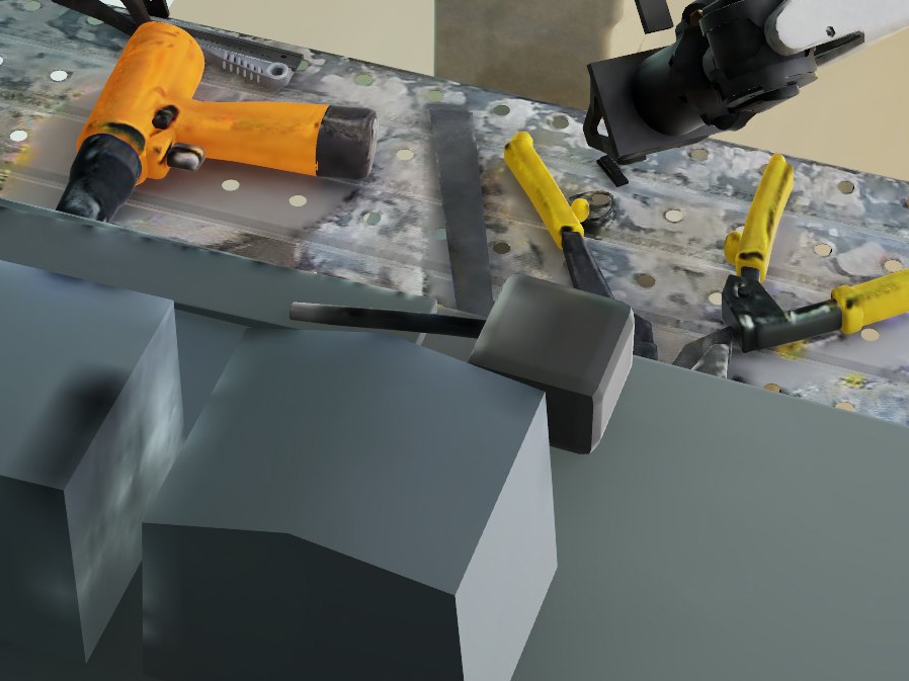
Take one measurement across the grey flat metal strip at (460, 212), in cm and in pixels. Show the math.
True size ≈ 2.9 cm
Edge pixels: (443, 215), (483, 209)
Size in the image = √((483 − 443)² + (215 − 209)²) = 40 px
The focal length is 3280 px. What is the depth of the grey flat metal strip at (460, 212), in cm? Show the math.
Distance = focal length × true size / size in the image = 3280 × 2.9 / 40 = 237.8 cm
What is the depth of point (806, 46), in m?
2.04
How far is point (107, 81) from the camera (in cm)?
230.6
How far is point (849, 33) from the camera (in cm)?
206.5
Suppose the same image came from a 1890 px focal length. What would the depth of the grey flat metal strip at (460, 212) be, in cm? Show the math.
Distance = focal length × true size / size in the image = 1890 × 2.9 / 40 = 137.0 cm
